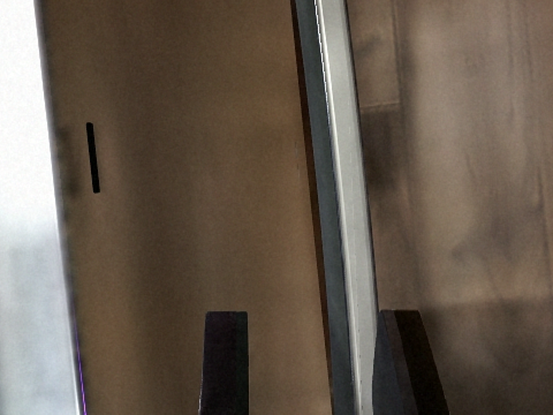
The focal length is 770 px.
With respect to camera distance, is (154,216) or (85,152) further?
(154,216)

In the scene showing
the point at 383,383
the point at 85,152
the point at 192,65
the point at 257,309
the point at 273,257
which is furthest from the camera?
the point at 273,257

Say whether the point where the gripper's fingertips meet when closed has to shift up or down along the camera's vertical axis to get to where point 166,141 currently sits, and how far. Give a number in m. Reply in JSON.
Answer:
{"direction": "up", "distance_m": 0.045}

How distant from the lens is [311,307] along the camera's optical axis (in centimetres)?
74.1

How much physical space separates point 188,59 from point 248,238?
12.2 cm

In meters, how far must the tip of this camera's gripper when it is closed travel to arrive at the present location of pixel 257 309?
0.24

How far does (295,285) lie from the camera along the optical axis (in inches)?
23.38

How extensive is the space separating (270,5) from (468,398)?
568mm

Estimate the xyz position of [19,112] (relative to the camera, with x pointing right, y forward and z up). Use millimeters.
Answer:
(-47, 140, 17)

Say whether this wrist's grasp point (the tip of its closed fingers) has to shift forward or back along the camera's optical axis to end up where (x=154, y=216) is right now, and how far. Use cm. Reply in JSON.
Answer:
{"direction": "forward", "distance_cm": 6.7}

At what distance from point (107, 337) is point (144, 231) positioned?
1.60 inches

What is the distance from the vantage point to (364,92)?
3.137ft

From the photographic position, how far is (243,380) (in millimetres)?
114

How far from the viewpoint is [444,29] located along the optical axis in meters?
0.93

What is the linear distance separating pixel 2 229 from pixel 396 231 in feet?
2.75

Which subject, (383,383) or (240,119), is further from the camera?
(240,119)

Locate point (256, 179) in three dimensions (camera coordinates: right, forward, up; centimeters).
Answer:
(-1.1, 42.2, 1.5)

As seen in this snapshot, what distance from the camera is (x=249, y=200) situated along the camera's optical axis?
1.268 ft

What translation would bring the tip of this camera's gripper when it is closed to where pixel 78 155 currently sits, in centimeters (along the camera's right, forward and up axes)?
(-4.5, 1.4, 3.6)

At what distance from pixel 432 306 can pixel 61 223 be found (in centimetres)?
85.1

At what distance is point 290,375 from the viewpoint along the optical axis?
498 mm

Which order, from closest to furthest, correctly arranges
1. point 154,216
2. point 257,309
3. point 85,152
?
point 85,152, point 154,216, point 257,309

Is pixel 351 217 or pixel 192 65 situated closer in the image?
pixel 351 217

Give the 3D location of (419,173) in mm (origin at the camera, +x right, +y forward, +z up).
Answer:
(175, 945, 41)

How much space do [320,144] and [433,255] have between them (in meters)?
0.80

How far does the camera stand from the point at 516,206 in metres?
0.92

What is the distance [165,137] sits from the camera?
0.734ft
